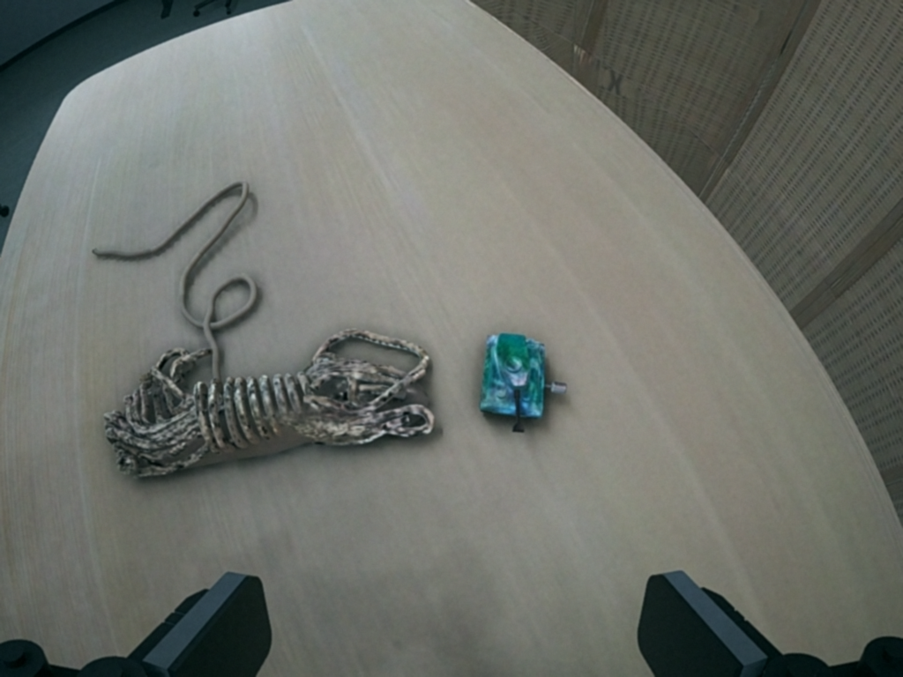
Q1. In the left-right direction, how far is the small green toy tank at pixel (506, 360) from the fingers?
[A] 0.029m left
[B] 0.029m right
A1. [B] 0.029m right

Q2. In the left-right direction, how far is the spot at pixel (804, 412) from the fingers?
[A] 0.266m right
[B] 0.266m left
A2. [A] 0.266m right

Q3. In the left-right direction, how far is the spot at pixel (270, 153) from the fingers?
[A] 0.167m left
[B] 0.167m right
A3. [A] 0.167m left

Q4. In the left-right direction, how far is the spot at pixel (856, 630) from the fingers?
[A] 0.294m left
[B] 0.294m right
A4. [B] 0.294m right

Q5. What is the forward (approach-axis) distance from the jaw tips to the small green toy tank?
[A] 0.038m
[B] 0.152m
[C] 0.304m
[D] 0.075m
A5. [B] 0.152m

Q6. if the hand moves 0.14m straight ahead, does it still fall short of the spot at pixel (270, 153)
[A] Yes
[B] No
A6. [A] Yes

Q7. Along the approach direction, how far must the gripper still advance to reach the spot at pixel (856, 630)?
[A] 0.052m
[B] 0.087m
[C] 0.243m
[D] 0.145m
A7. [B] 0.087m

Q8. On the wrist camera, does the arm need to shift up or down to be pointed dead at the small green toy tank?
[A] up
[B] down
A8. [A] up

